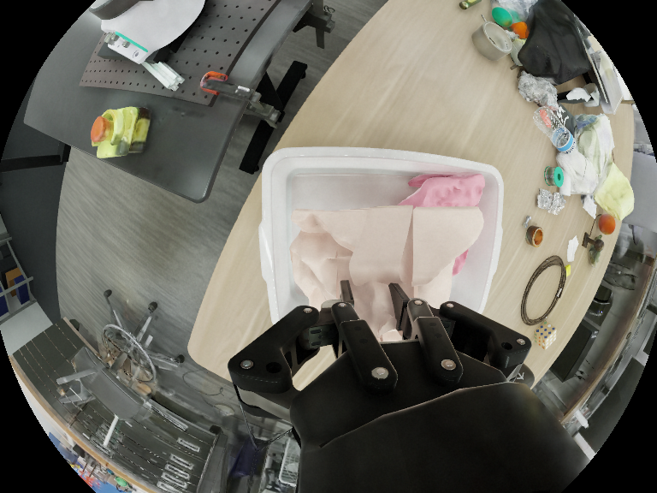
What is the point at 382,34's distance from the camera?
0.30 metres

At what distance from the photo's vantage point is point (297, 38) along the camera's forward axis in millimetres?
849

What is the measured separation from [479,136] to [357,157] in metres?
0.29

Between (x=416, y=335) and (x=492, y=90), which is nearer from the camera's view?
(x=416, y=335)

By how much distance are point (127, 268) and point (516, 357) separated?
1.77 metres

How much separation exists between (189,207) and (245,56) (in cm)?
100.2

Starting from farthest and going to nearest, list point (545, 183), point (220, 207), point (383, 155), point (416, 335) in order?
1. point (220, 207)
2. point (545, 183)
3. point (383, 155)
4. point (416, 335)

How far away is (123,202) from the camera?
102.9 centimetres

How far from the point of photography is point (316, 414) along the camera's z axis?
0.186ft

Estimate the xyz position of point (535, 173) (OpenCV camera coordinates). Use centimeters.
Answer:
(48.2, -17.0, 37.1)

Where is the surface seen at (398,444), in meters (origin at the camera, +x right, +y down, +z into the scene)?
(0.012, 0.034, 0.029)

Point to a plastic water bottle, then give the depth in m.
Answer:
(563, 145), 0.311 m

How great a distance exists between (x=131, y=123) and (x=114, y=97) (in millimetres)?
162

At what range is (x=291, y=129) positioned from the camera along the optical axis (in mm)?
347

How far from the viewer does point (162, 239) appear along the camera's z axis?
3.603ft

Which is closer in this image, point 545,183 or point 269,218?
point 269,218

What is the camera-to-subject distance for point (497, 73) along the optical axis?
12.38 inches

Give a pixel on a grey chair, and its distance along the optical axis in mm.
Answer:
(124, 401), 732 mm

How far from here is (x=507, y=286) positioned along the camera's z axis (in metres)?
0.44
